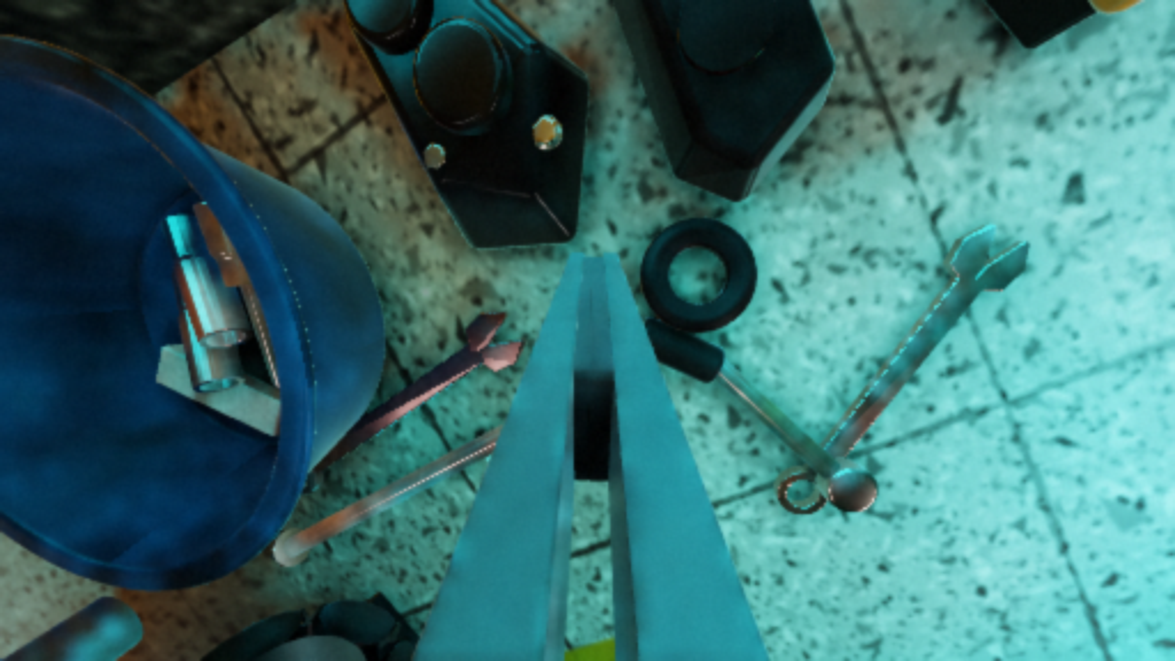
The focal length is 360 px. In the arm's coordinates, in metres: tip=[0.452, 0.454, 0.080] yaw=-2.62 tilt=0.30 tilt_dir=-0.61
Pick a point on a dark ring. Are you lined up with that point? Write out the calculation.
Dark ring: pixel (671, 310)
Spot straight below the gripper: (618, 273)
Error right in the picture ≈ 0.029 m
Error up in the picture ≈ -0.018 m
Picture right, in the arm's axes = (cos(yaw), sin(yaw)) = (cos(-2.62), sin(-2.62)) = (-0.867, -0.498)
Picture up, in the arm's axes = (-sin(yaw), cos(yaw)) = (0.498, -0.867)
Move = error right × picture right + error up × picture up = 0.029 × (-0.867, -0.498) + (-0.018) × (0.498, -0.867) = (-0.034, 0.001) m
Goal = tip + move = (0.452, 0.454) + (-0.034, 0.001) = (0.418, 0.455) m
Length of the move = √((-0.034)² + 0.001²) = 0.034 m
Lined up (within 0.02 m)? 0.034 ≥ 0.02, so no
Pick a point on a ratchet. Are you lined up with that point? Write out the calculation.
Ratchet: pixel (687, 350)
Spot straight below the gripper: (618, 273)
Error right in the picture ≈ 0.038 m
Error up in the picture ≈ -0.038 m
Picture right, in the arm's axes = (cos(yaw), sin(yaw)) = (cos(-2.62), sin(-2.62)) = (-0.867, -0.498)
Picture up, in the arm's axes = (-sin(yaw), cos(yaw)) = (0.498, -0.867)
Move = error right × picture right + error up × picture up = 0.038 × (-0.867, -0.498) + (-0.038) × (0.498, -0.867) = (-0.052, 0.014) m
Goal = tip + move = (0.452, 0.454) + (-0.052, 0.014) = (0.400, 0.468) m
Length of the move = √((-0.052)² + 0.014²) = 0.054 m
Lined up (within 0.02 m)? 0.054 ≥ 0.02, so no
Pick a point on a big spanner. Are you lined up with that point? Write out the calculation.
Big spanner: pixel (384, 416)
Spot straight below the gripper: (618, 273)
Error right in the picture ≈ -0.152 m
Error up in the picture ≈ -0.097 m
Picture right, in the arm's axes = (cos(yaw), sin(yaw)) = (cos(-2.62), sin(-2.62)) = (-0.867, -0.498)
Picture up, in the arm's axes = (-sin(yaw), cos(yaw)) = (0.498, -0.867)
Move = error right × picture right + error up × picture up = -0.152 × (-0.867, -0.498) + (-0.097) × (0.498, -0.867) = (0.083, 0.160) m
Goal = tip + move = (0.452, 0.454) + (0.083, 0.160) = (0.535, 0.614) m
Length of the move = √(0.083² + 0.160²) = 0.180 m
Lined up (within 0.02 m)? 0.180 ≥ 0.02, so no
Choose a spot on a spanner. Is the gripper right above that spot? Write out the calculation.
Spanner: pixel (967, 274)
Spot straight below the gripper: (618, 273)
Error right in the picture ≈ 0.170 m
Error up in the picture ≈ 0.004 m
Picture right, in the arm's axes = (cos(yaw), sin(yaw)) = (cos(-2.62), sin(-2.62)) = (-0.867, -0.498)
Picture up, in the arm's axes = (-sin(yaw), cos(yaw)) = (0.498, -0.867)
Move = error right × picture right + error up × picture up = 0.170 × (-0.867, -0.498) + 0.004 × (0.498, -0.867) = (-0.145, -0.088) m
Goal = tip + move = (0.452, 0.454) + (-0.145, -0.088) = (0.307, 0.366) m
Length of the move = √((-0.145)² + (-0.088)²) = 0.170 m
Lined up (within 0.02 m)? 0.170 ≥ 0.02, so no
